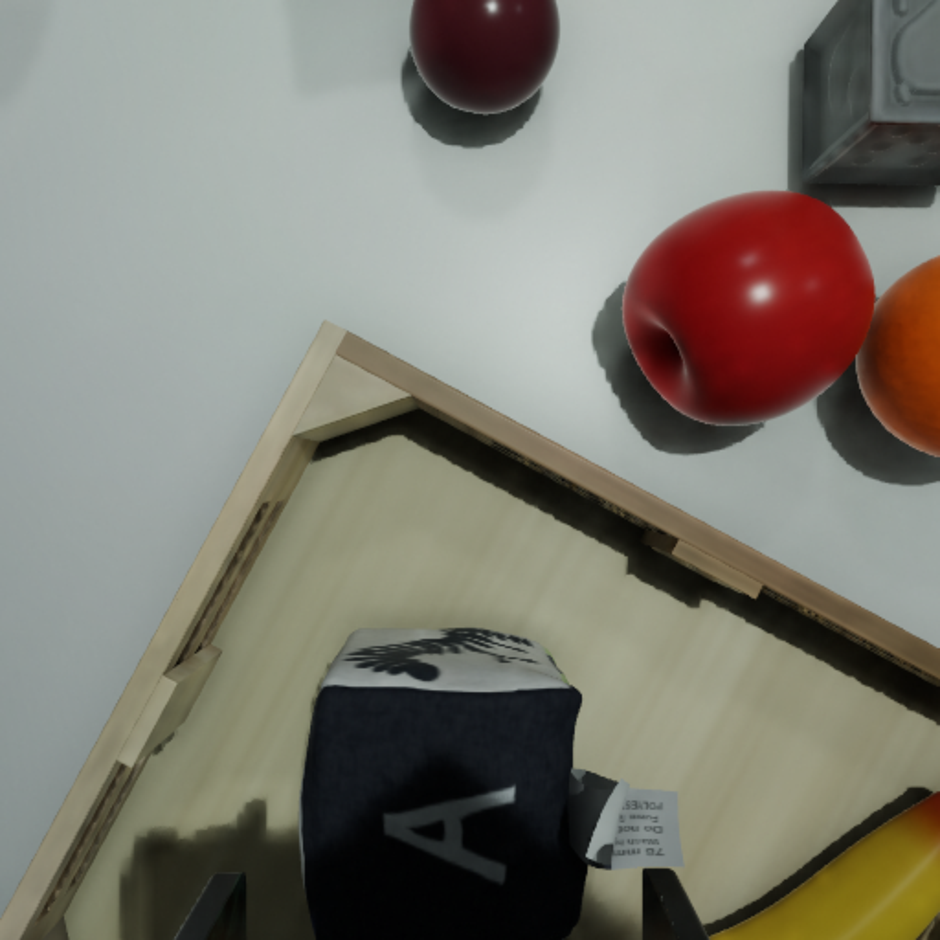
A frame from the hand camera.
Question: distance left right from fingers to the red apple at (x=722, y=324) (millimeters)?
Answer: right by 79

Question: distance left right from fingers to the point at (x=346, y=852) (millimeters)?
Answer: left by 29

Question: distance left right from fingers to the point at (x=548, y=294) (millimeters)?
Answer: right by 35

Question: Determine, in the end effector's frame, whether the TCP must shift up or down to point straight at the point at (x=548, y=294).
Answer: up

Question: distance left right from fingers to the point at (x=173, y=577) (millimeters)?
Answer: left by 108

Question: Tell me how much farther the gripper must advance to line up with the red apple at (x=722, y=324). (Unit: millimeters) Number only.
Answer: 50

